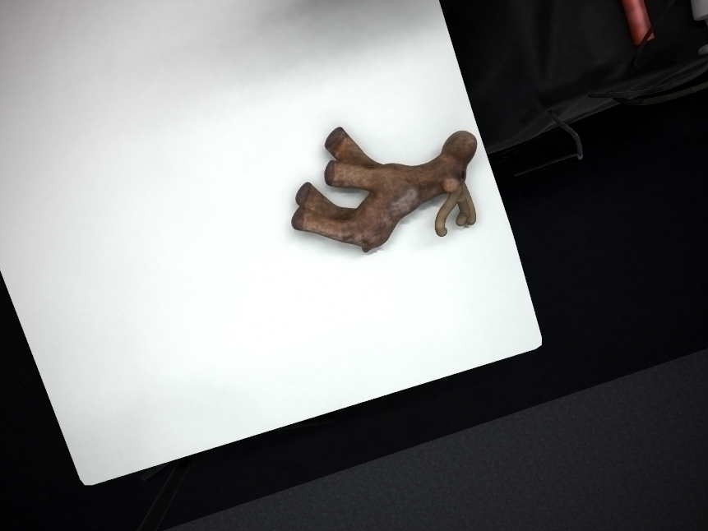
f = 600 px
Query: the spot at pixel column 43, row 443 or the spot at pixel column 126, row 256 nearer to camera
Result: spot at pixel column 126, row 256
Query: Give the depth of the spot at pixel column 572, row 457 relative to the camera. (Unit: cm) Digits only.
Result: 156.3
Query: What's the camera's distance to the brown plush moose at pixel column 396, row 182 (cm)? Digits only.
Result: 68.2
Query: For this image, is the spot at pixel column 111, row 70 less than 100 centimetres away from the camera?
Result: yes
Query: Depth reading at the spot at pixel column 222, row 250 (cm)? Digits only.
Result: 73.5
Query: depth from camera for the spot at pixel column 431, row 467
(Unit: cm) Digits only.
Result: 154.1
Query: distance from camera to the spot at pixel column 499, row 380 (cm)? Digits only.
Result: 153.5
Query: How distant is the brown plush moose at pixel column 396, row 182 from the spot at pixel column 111, row 70 (cm)? Digits only.
Result: 36.4
